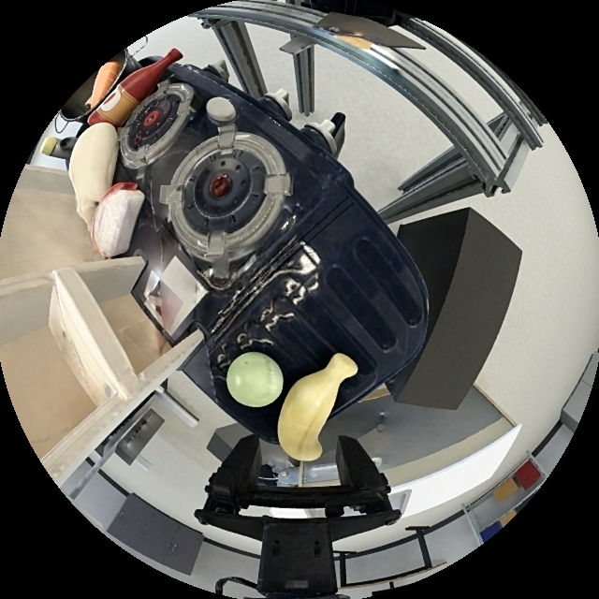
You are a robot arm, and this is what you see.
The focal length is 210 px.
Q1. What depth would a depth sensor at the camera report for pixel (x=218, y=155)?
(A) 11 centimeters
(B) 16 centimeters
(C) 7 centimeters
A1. (A) 11 centimeters

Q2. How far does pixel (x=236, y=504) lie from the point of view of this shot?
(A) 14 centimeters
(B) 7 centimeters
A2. (B) 7 centimeters

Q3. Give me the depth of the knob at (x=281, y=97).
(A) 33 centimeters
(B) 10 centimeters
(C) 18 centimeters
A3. (B) 10 centimeters

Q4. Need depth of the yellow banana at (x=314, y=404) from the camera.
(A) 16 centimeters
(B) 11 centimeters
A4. (B) 11 centimeters

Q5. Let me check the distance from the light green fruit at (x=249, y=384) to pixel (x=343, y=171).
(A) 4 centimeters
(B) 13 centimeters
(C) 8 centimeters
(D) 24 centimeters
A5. (B) 13 centimeters

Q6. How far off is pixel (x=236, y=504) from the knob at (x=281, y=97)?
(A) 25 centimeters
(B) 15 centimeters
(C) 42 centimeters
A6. (A) 25 centimeters

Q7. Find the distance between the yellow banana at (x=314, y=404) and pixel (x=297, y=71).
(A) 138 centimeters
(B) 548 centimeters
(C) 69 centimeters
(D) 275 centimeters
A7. (C) 69 centimeters

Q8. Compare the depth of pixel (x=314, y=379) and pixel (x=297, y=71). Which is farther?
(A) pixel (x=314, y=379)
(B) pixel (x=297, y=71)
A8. (B) pixel (x=297, y=71)

